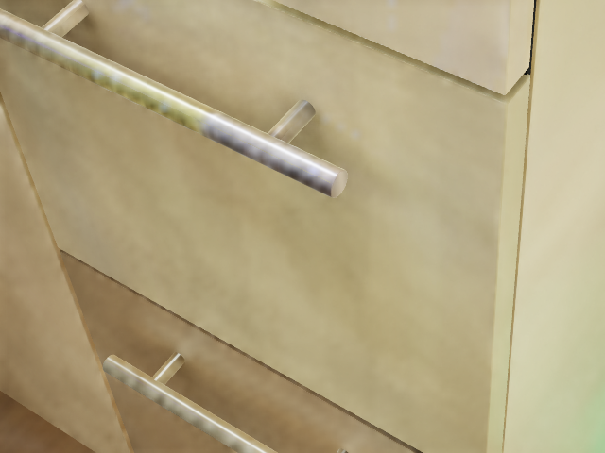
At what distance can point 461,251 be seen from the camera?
52.3 centimetres

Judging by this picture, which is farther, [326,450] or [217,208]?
[326,450]

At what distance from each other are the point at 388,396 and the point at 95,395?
0.351m

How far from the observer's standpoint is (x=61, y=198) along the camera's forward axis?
0.731 m

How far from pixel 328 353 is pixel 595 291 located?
0.489 ft

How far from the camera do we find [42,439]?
45.52 inches

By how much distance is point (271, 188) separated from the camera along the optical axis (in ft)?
1.903

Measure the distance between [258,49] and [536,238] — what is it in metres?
0.145

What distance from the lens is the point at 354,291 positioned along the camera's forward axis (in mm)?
599

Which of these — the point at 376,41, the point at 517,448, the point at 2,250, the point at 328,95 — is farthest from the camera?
the point at 2,250

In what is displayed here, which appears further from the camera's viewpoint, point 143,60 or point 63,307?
point 63,307

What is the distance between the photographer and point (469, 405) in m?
0.608

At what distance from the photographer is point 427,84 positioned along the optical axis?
46.2 cm

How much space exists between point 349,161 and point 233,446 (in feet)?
0.895

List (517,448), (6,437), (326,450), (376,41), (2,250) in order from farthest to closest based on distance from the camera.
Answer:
(6,437), (2,250), (326,450), (517,448), (376,41)

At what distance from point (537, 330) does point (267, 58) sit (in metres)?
0.202

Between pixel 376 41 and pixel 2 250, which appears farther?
pixel 2 250

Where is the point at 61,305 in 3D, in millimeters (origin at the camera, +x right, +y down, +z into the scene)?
(-162, 53, 852)

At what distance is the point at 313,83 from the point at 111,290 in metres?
0.319

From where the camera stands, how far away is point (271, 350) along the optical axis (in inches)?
27.61

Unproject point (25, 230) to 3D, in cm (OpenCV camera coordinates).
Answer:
(-17.5, 0.3, 80.0)

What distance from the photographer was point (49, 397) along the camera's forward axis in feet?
3.332

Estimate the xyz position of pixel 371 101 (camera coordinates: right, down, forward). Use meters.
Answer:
(0.027, -0.048, 0.489)
